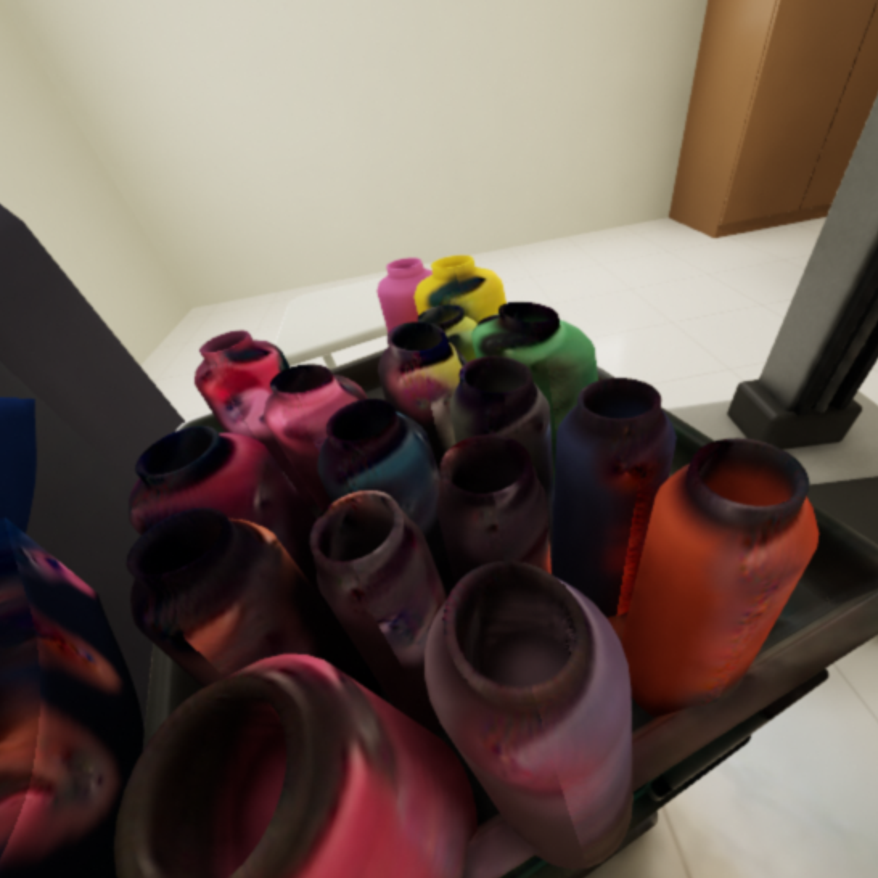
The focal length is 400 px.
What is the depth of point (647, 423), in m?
0.11
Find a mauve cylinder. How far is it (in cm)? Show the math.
Location: (570, 727)
Edge pixels: (466, 763), (625, 657)
Apparent size = sqrt((625 - 466)**2 + (763 - 657)**2) = 191 px
Physical size ~ 3.5 cm
Depth = focal length * physical size / apparent size = 400 * 3.5 / 191 = 7.3 cm
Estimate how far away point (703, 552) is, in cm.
8.8
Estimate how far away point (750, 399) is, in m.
0.78
